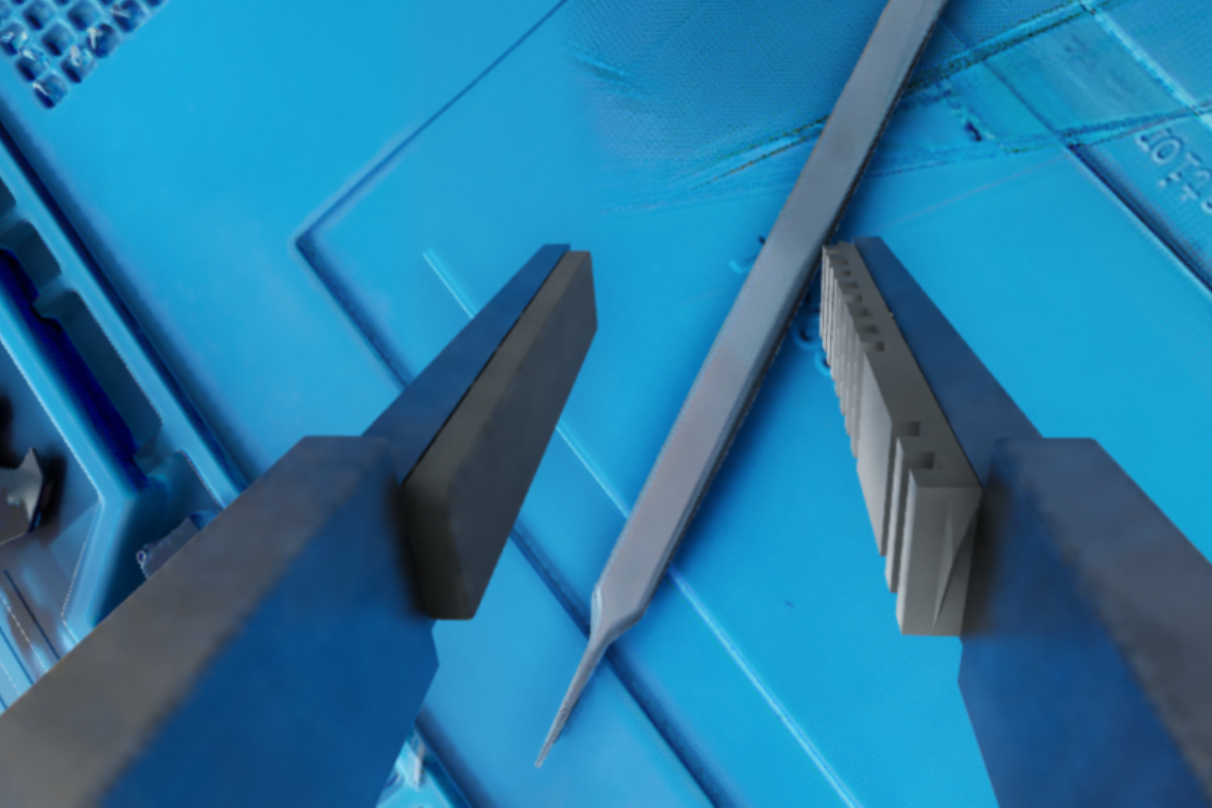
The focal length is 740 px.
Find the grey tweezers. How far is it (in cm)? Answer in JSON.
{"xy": [630, 570], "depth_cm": 12.2}
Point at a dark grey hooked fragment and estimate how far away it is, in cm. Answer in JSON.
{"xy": [21, 497], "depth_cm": 14.5}
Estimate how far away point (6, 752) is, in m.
0.03
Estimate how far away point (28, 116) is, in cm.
15.8
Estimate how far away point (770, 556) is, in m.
0.13
